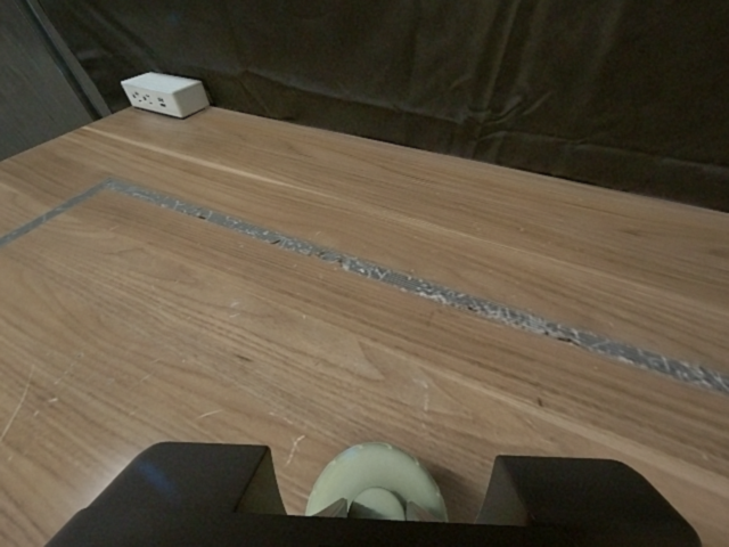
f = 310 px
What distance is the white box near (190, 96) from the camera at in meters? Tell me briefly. Estimated at 0.575 meters.
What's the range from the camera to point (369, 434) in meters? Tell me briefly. Looks like 0.223 meters.
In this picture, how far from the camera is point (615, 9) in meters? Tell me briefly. The camera is 0.298 meters from point (615, 9).
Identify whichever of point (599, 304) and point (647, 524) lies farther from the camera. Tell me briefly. Point (599, 304), by depth.
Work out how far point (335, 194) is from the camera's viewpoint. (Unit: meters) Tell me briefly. Estimated at 0.416 meters.
